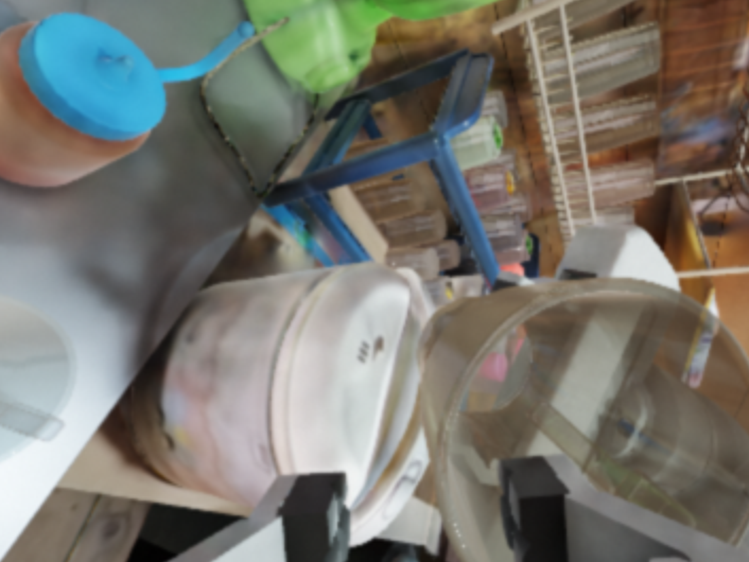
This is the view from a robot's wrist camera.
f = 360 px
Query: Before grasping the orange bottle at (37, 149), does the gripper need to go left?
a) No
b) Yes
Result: b) Yes
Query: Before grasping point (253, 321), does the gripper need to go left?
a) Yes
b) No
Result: a) Yes
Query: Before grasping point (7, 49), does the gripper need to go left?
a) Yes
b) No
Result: a) Yes
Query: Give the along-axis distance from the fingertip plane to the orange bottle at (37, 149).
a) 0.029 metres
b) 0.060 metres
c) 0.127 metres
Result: c) 0.127 metres
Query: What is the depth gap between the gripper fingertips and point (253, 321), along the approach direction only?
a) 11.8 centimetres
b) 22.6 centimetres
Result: b) 22.6 centimetres
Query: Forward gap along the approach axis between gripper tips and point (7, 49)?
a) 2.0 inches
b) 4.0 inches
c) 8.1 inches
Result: b) 4.0 inches
